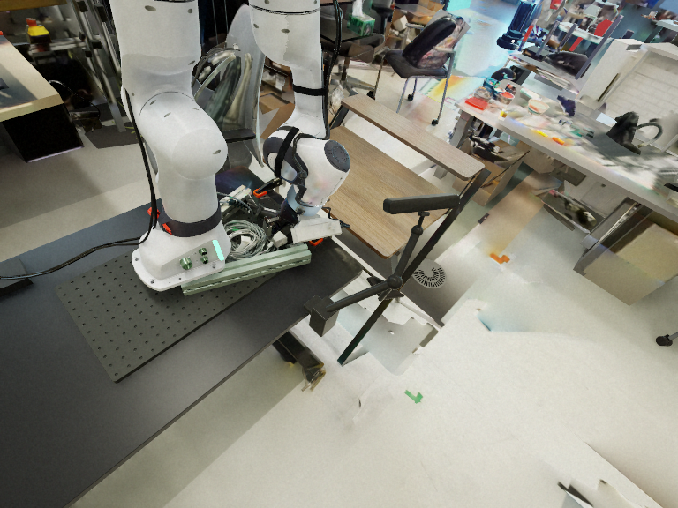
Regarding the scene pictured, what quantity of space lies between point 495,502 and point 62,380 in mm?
1463

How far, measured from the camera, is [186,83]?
56.7 cm

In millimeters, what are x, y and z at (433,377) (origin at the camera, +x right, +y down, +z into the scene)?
(437, 572, 1528)

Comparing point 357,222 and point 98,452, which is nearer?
point 98,452

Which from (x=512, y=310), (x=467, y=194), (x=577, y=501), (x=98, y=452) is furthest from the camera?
(x=512, y=310)

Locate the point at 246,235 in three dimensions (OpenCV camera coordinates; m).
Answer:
(-0.269, -0.055, 0.958)

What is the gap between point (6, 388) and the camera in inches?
25.17

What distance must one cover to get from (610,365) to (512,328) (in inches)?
20.39

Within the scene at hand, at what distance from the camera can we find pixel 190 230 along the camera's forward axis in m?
0.703

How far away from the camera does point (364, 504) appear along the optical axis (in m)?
1.181

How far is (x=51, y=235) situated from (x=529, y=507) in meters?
2.493

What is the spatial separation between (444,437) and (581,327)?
1.098 m

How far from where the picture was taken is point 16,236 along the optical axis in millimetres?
1667

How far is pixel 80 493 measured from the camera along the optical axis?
56.1 centimetres

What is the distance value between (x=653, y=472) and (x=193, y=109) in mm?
2150

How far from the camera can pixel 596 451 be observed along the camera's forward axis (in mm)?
1424

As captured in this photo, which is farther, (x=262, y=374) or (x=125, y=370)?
(x=262, y=374)

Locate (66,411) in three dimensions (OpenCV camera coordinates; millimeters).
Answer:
(-522, 302, 631)

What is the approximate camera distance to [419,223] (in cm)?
73.9

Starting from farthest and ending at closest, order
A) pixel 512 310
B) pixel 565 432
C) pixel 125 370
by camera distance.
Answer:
pixel 512 310
pixel 565 432
pixel 125 370

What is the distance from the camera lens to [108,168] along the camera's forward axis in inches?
82.02

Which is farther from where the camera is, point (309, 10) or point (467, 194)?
point (467, 194)

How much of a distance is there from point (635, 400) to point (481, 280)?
0.891 metres
